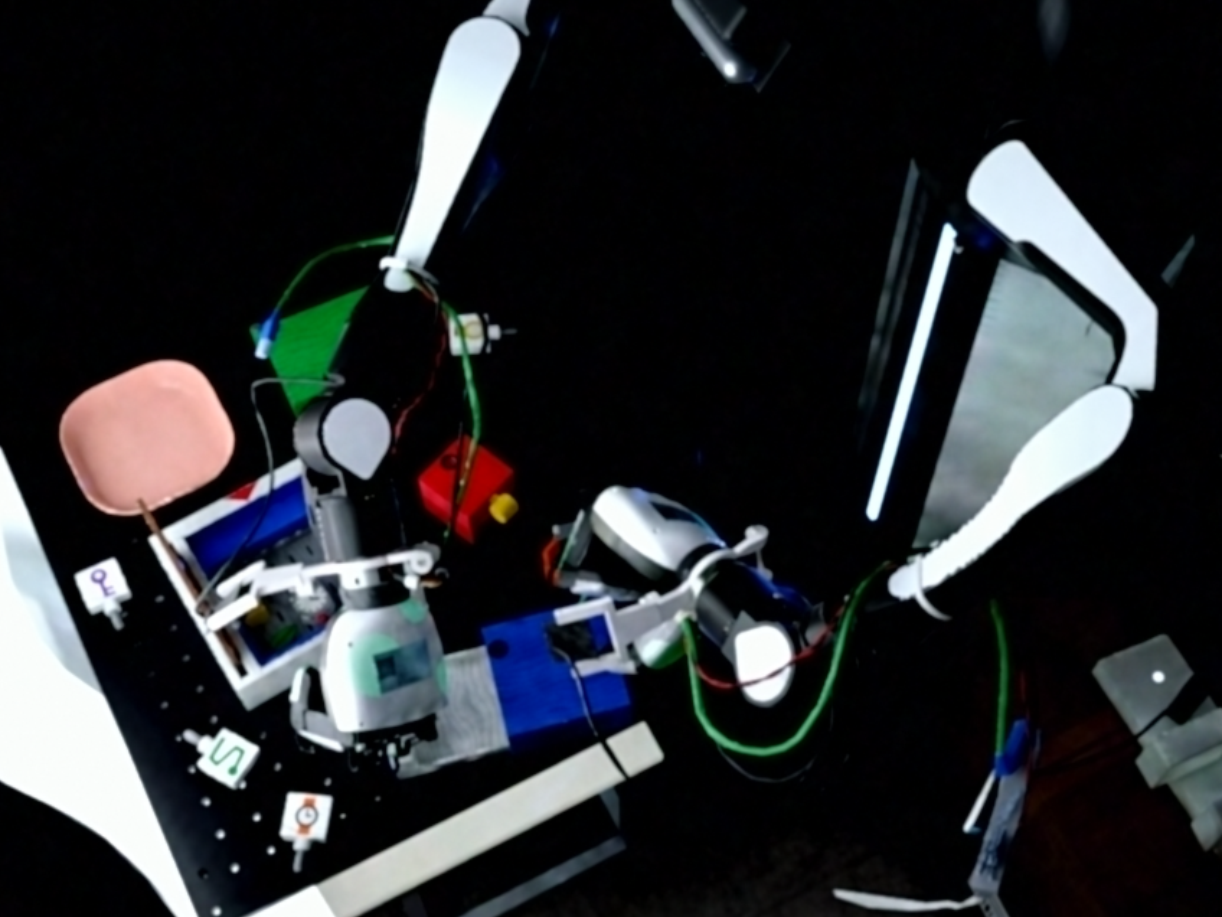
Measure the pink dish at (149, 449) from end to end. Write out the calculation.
Real span ≈ 13.2 cm
Edges: (75, 471), (219, 403)
Span in the image = √((219 - 75)² + (471 - 403)²) = 159 px
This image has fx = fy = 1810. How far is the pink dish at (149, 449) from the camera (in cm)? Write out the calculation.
Distance = focal length · real span / span in the image = 1810 · 13.2 / 159 = 150.3 cm
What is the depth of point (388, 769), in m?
1.438
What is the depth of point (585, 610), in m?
1.247
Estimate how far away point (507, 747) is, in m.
1.435
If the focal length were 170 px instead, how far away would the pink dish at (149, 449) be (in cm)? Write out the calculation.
Distance = focal length · real span / span in the image = 170 · 13.2 / 159 = 14.1 cm
